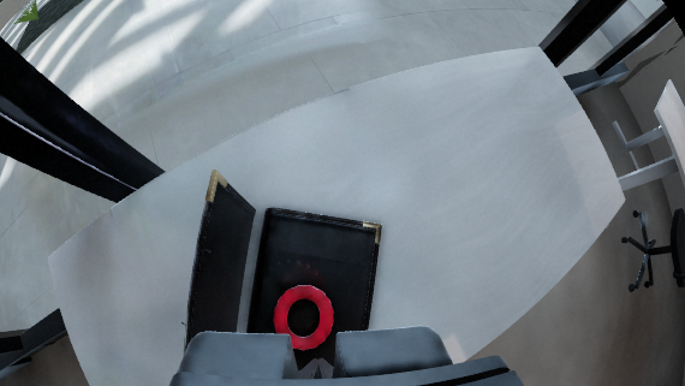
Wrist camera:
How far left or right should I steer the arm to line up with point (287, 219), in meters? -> My estimate is 0.04 m to the left.
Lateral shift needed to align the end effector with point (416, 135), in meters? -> My estimate is 0.15 m to the right.
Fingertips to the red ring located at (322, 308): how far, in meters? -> Approximately 0.18 m.
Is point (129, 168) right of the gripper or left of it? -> left
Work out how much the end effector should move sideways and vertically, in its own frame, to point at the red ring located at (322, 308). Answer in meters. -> Move the gripper 0.01 m to the right and 0.09 m down.
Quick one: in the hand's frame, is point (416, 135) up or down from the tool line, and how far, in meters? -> Should be 0.11 m up.
